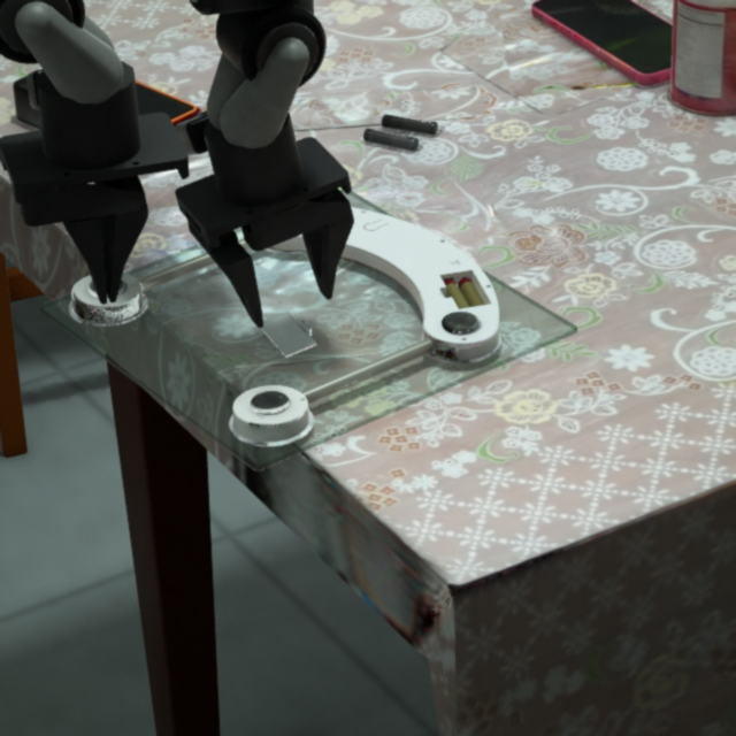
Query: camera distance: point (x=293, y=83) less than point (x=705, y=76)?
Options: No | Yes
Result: Yes
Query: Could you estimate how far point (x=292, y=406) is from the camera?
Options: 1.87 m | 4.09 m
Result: 1.87 m
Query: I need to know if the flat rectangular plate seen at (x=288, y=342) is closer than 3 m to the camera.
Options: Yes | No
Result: Yes
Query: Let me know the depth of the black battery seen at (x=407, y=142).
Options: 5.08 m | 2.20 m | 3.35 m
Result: 2.20 m
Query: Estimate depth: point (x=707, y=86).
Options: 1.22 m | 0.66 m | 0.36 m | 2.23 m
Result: 2.23 m
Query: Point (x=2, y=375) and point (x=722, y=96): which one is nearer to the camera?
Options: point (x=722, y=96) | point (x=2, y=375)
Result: point (x=722, y=96)
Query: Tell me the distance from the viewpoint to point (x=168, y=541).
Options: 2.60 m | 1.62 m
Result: 2.60 m
